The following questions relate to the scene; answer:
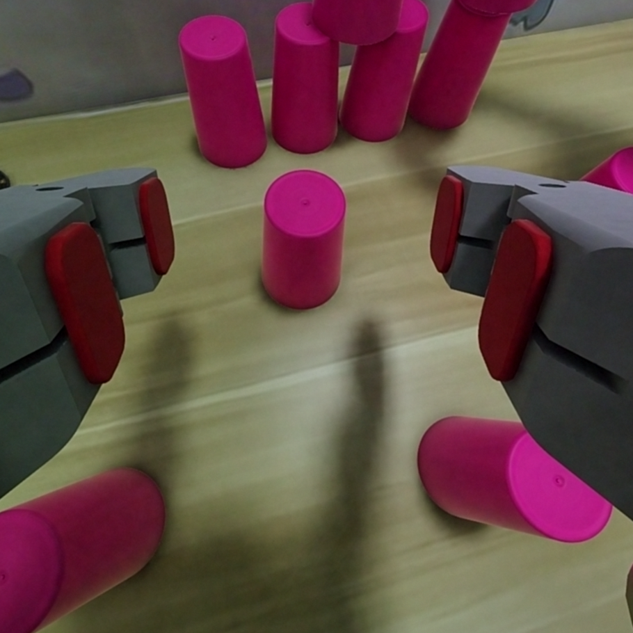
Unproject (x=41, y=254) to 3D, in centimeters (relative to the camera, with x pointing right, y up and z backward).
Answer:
(-4.5, 1.0, -5.5)

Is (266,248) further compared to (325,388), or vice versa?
(325,388)

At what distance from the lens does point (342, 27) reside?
215mm

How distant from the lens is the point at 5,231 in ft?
0.166

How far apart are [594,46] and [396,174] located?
0.281m

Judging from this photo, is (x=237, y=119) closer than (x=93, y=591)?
No

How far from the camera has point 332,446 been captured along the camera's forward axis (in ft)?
0.736

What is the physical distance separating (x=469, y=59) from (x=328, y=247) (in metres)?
0.203

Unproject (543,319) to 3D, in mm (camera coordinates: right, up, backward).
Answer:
(38, -1, -60)

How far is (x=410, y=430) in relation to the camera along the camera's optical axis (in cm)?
23.1

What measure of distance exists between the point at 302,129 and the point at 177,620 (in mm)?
332

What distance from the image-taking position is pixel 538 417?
0.206 ft

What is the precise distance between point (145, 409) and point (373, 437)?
0.148 m

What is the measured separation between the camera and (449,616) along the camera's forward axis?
200 millimetres

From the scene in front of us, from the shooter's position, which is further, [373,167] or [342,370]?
[373,167]

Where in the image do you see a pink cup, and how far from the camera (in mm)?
[309, 197], 183 mm

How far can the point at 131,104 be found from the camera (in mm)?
306

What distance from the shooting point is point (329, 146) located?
30.3 cm
